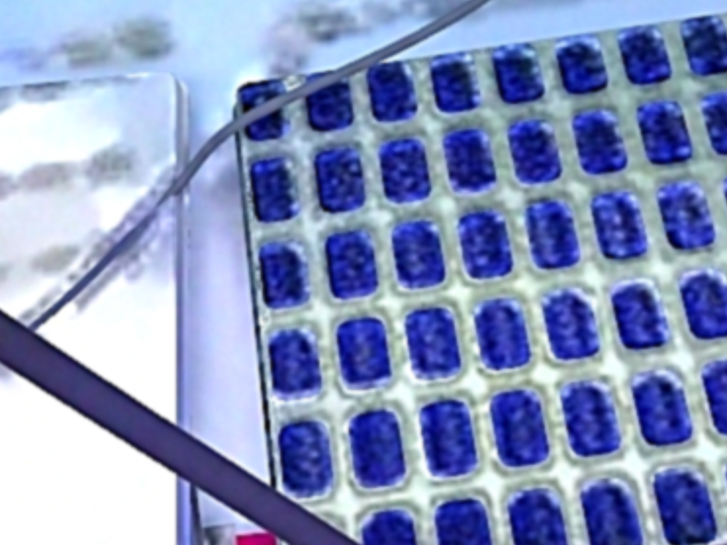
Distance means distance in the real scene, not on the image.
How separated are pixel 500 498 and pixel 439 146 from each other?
0.531 ft

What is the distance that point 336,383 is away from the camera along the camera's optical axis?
2.266 ft

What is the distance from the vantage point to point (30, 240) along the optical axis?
2.530ft

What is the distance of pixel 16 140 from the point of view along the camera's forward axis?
0.80 m

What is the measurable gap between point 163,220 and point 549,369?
7.31 inches

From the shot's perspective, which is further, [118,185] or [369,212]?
[118,185]

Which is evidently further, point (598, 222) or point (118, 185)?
point (118, 185)

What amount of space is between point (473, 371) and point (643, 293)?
0.07 meters

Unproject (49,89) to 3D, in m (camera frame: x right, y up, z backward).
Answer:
(-0.139, 0.081, -0.815)

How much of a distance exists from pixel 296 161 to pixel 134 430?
45.1cm

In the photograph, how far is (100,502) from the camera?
70.0cm

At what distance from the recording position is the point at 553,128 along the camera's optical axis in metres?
0.75

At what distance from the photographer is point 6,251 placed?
2.522 ft

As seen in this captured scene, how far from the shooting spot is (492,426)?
67.5 cm

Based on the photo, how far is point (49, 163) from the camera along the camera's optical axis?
0.79m

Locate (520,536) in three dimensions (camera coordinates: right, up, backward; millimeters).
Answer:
(56, -94, -649)

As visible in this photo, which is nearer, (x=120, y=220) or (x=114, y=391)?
(x=114, y=391)
